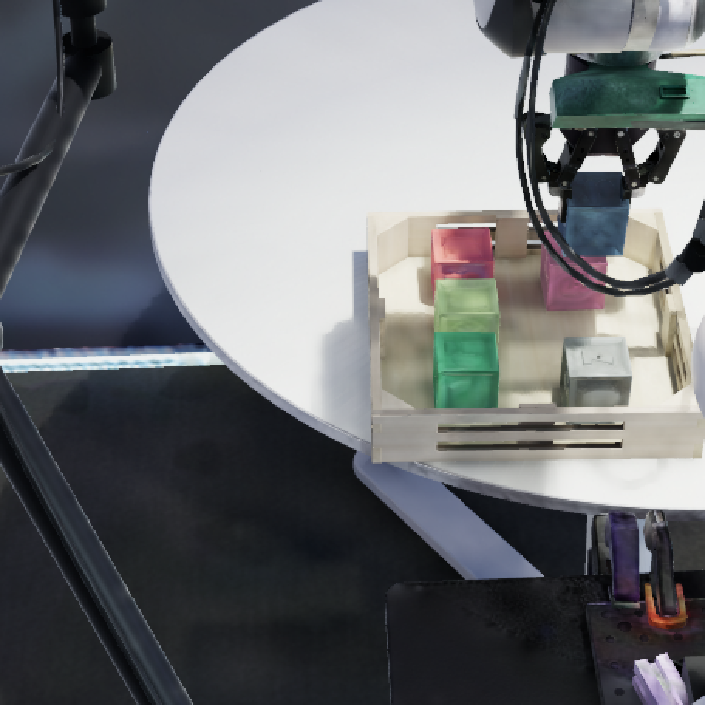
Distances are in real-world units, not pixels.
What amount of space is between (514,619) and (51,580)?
4.093ft

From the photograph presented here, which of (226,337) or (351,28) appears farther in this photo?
(351,28)

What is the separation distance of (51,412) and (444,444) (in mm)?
1310

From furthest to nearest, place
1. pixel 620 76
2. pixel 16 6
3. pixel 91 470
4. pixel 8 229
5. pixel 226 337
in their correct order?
pixel 91 470 > pixel 16 6 > pixel 226 337 > pixel 620 76 > pixel 8 229

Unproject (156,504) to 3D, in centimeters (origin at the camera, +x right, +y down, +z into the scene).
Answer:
(-27.1, 21.1, 270.5)

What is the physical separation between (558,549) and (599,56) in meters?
1.18

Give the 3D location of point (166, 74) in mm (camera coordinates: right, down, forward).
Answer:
(-252, -375, 2646)

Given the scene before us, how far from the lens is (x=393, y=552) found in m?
2.62

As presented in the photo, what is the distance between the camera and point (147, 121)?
2690mm

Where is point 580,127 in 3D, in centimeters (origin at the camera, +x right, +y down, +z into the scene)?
(18.1, -17.8, 154.3)

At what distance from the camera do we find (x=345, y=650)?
2487 millimetres

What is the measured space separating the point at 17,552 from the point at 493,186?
98.8cm

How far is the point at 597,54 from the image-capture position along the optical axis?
1.56 meters

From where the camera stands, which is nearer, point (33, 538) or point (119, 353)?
point (33, 538)

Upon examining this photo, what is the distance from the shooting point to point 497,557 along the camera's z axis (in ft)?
8.46

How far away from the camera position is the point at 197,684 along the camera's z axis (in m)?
2.45

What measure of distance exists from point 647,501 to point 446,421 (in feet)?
0.59

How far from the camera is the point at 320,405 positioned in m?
1.71

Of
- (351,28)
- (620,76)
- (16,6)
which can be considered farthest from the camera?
(16,6)

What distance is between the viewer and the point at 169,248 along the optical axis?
6.236 feet

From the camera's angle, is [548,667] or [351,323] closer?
[548,667]

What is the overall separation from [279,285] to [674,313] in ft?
1.24

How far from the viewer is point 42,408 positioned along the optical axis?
287.0cm
